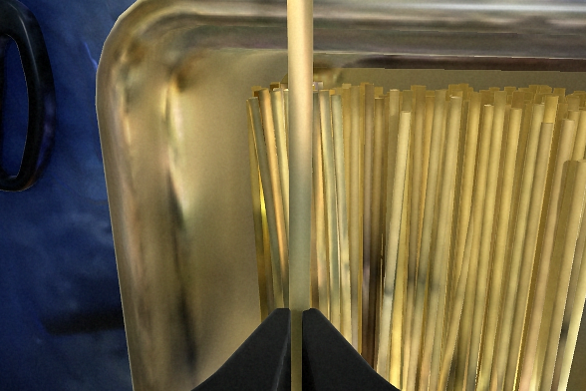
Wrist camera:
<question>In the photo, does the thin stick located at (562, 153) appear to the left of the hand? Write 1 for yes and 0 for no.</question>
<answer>0</answer>
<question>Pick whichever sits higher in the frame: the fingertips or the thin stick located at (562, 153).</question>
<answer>the thin stick located at (562, 153)</answer>
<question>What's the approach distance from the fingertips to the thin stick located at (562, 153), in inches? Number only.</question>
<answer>3.1</answer>
